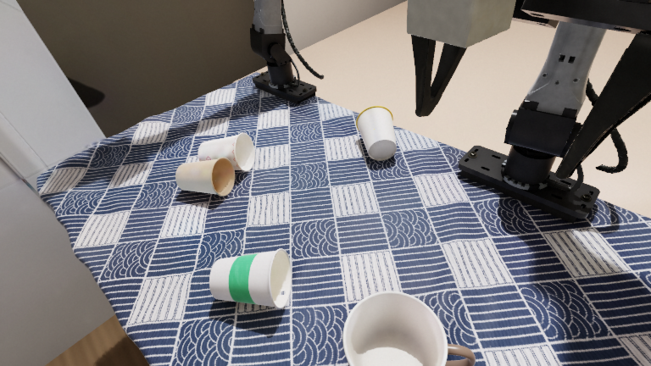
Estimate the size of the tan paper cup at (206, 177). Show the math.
Real size ≈ 10.5 cm
Endpoints: (175, 177), (234, 177)
Size in pixels = 234 - 175 = 59 px
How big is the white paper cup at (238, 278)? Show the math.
Real size ≈ 11.1 cm
Endpoints: (209, 278), (291, 278)
Size in pixels = 291 - 209 = 82 px
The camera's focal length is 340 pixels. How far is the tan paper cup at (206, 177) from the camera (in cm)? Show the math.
Distance = focal length * real size / size in pixels = 340 * 10.5 / 59 = 60.5 cm
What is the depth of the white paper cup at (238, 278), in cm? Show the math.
Distance = focal length * real size / size in pixels = 340 * 11.1 / 82 = 46.0 cm
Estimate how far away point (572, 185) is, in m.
0.53
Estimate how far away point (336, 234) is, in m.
0.54
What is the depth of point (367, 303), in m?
0.38
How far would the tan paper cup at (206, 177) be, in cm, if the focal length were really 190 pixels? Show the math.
Distance = focal length * real size / size in pixels = 190 * 10.5 / 59 = 33.8 cm
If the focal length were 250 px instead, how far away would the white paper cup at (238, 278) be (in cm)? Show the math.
Distance = focal length * real size / size in pixels = 250 * 11.1 / 82 = 33.8 cm
